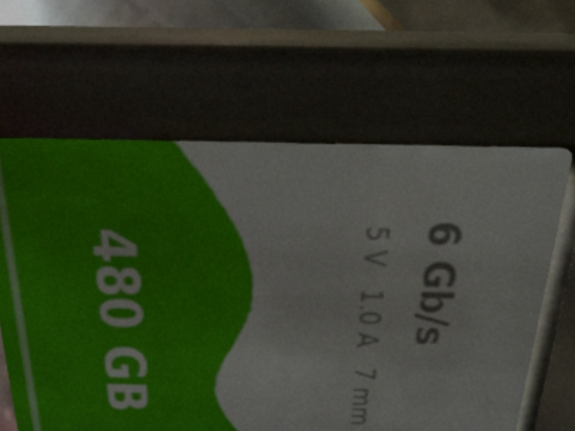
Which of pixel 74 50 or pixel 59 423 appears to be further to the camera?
pixel 59 423

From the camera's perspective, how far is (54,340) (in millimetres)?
103

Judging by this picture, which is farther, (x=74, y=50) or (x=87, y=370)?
(x=87, y=370)

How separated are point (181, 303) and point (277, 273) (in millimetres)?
12

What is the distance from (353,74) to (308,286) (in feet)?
0.09

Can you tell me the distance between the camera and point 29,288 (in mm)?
99

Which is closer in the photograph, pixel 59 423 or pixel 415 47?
pixel 415 47

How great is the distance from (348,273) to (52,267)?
34 millimetres

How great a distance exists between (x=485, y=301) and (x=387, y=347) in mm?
13

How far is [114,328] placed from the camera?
10.2cm

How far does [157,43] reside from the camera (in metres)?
0.09

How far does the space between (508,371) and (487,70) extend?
0.129ft

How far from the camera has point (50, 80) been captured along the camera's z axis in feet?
0.28

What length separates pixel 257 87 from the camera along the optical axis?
86 millimetres

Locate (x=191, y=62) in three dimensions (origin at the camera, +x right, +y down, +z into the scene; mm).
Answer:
(-10, -15, 85)

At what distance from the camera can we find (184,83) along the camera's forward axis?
0.283 feet

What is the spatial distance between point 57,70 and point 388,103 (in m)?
0.03

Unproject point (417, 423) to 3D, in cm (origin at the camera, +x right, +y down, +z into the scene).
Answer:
(1.6, 2.6, 11.0)

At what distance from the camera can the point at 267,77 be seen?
0.09 meters

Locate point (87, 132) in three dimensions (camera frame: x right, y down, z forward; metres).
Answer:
(-0.021, -0.009, 0.089)

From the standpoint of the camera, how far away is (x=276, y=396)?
0.352 ft
